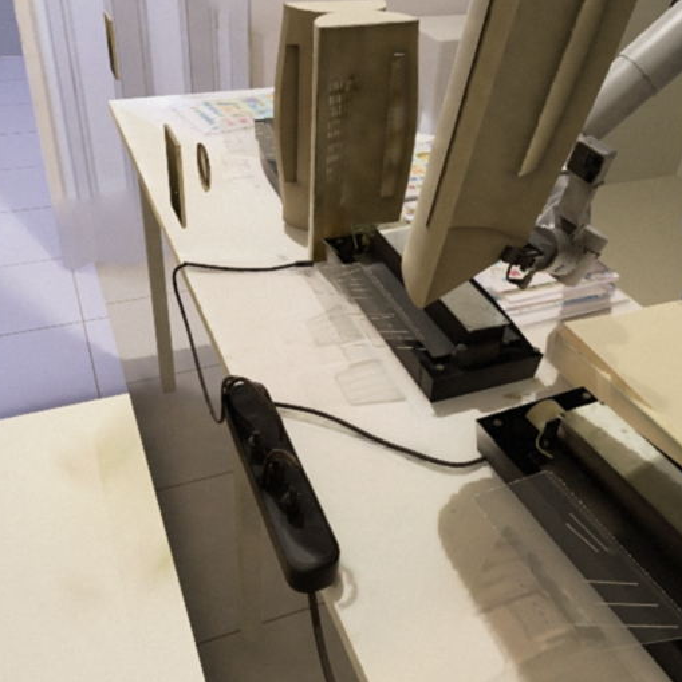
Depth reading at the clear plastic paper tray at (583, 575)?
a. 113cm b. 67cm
b.
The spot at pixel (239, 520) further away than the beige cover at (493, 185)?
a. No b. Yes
b.
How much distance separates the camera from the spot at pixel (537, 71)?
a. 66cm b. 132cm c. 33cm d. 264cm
a.
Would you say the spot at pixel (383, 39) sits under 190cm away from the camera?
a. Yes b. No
a.
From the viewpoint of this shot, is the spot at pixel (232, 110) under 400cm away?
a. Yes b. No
a.
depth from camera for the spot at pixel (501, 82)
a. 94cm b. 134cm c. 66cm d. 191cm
c.
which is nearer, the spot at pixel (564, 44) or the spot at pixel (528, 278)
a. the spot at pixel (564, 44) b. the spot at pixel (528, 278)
a.
